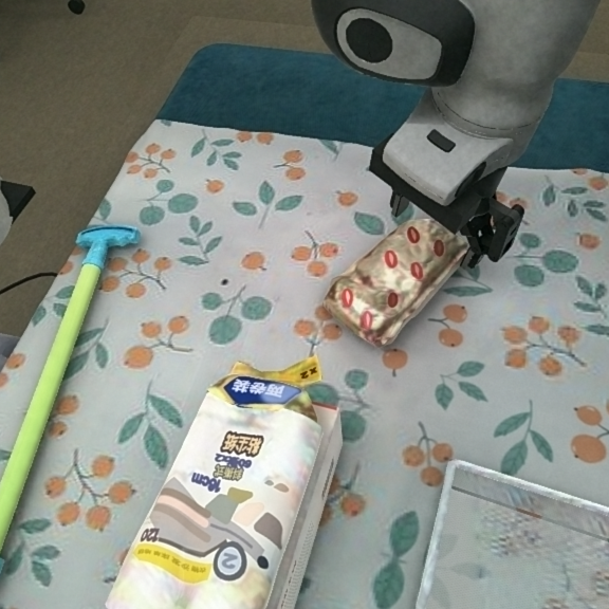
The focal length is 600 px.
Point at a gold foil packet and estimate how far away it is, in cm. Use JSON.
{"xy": [366, 293], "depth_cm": 60.3}
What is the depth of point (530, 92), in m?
0.402
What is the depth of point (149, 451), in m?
0.555
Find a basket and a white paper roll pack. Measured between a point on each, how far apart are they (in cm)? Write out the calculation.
Basket: at (584, 573), depth: about 47.8 cm
White paper roll pack: at (180, 559), depth: about 38.8 cm
Offset in the image plane: about 30.4 cm
Depth offset = 47.8 - 38.8 = 9.0 cm
Distance = sqrt(offset in the image plane^2 + depth offset^2) = sqrt(30.4^2 + 9.0^2) = 31.7 cm
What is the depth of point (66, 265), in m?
0.681
